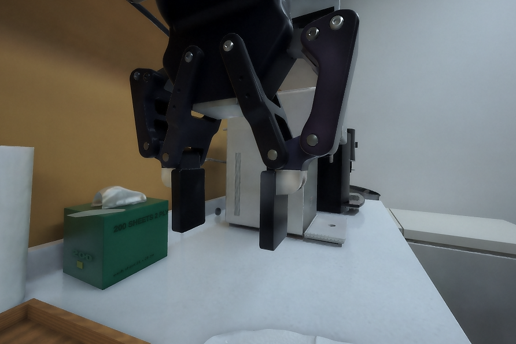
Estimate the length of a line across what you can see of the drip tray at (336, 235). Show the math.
Real size ≈ 9.8 cm
Edges: (307, 226), (346, 231)
Apparent size = √((346 - 307)² + (231 - 226)²) = 39 px
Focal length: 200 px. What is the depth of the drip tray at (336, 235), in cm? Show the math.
Depth = focal length · real size / apparent size = 200 · 9.8 / 39 = 50.3 cm
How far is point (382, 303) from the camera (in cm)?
28.3
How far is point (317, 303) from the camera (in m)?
0.280
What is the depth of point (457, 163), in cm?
127.1
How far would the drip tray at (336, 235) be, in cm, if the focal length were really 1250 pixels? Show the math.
Depth = focal length · real size / apparent size = 1250 · 9.8 / 39 = 314.1 cm
